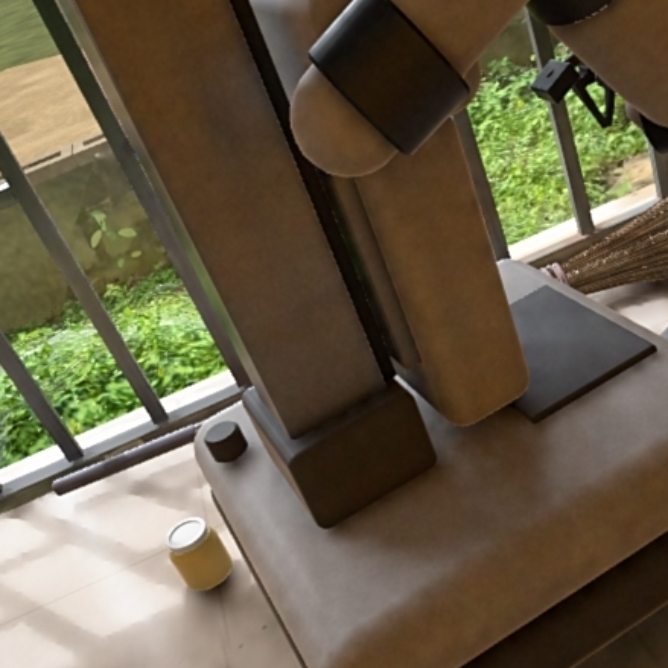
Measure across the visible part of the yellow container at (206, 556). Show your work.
Real size ≈ 6.3 cm
Endpoints: (179, 574), (224, 545)
Apparent size = √((224 - 179)² + (574 - 545)²) = 54 px
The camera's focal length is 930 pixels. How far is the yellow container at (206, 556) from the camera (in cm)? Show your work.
Depth = focal length × real size / apparent size = 930 × 6.3 / 54 = 108.5 cm
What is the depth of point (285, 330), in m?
0.772
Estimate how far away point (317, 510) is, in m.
0.828
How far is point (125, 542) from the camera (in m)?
1.272
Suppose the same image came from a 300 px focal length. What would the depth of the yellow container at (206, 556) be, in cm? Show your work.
Depth = focal length × real size / apparent size = 300 × 6.3 / 54 = 35.0 cm
